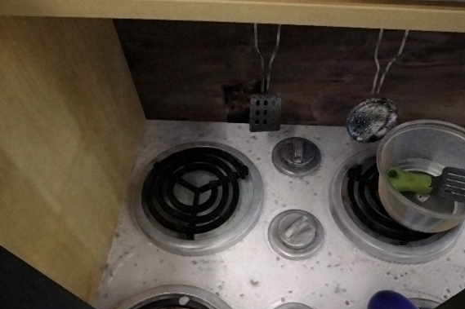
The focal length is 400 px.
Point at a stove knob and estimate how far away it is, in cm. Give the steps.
Position in the image: (301, 229)
Edges: (277, 231), (315, 231)
Span in pixels = 315 − 277 = 38 px
Real span ≈ 3.6 cm
Depth = focal length × real span / span in pixels = 400 × 3.6 / 38 = 37.9 cm
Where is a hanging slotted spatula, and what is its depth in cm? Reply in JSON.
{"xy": [270, 116], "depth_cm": 37.1}
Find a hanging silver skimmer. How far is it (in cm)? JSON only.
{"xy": [391, 121], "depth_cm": 37.2}
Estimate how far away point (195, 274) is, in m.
0.364
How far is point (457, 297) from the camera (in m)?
0.064
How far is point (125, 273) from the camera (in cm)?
36.4
